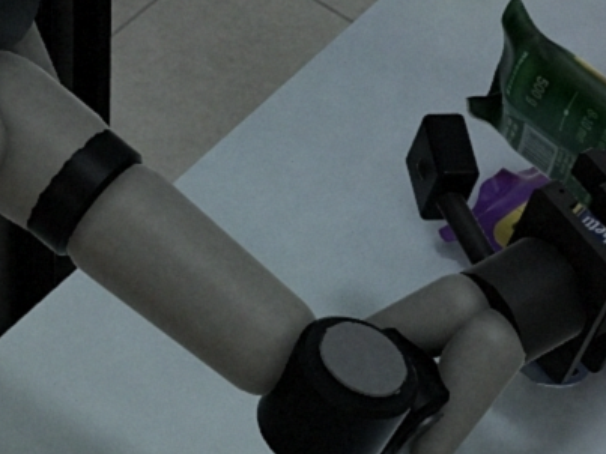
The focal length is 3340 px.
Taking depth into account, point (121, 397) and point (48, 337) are 0.2 feet apart.
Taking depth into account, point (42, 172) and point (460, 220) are 0.7 feet apart.
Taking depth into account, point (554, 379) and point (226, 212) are 0.9 feet apart.
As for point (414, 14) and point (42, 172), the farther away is point (414, 14).
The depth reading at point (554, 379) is 5.7 feet.
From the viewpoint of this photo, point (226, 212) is 6.3 feet away.
